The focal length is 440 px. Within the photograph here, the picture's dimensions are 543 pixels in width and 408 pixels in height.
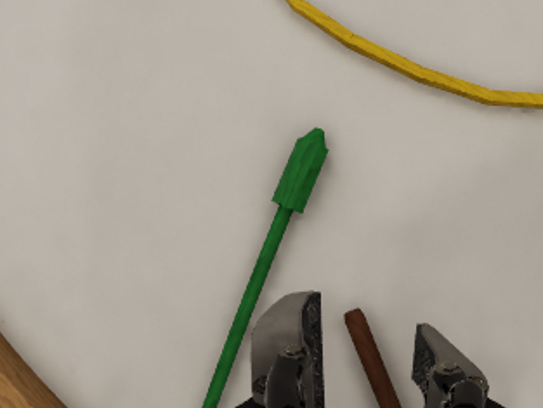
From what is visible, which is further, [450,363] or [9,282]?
[9,282]

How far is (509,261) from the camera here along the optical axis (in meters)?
0.216

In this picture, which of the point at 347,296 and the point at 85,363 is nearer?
the point at 347,296

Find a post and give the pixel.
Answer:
(358, 318)

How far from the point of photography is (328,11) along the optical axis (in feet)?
0.829

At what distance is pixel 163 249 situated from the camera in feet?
0.830

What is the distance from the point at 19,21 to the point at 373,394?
37.0cm

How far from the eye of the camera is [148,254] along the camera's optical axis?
0.835 feet

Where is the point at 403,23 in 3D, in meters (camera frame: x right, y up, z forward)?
(0.076, 0.110, 0.243)

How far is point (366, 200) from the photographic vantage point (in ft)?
0.769

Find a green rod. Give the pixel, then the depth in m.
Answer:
(295, 174), 0.226 m

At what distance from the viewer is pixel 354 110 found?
24.2 cm

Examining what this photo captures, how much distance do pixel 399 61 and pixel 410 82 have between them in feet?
0.046

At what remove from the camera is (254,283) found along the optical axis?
22.9 centimetres

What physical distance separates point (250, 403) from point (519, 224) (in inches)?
6.87

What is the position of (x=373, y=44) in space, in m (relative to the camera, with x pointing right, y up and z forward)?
(0.056, 0.091, 0.236)

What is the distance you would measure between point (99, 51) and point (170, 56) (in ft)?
0.189

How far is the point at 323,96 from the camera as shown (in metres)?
0.246

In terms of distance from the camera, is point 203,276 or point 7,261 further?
point 7,261
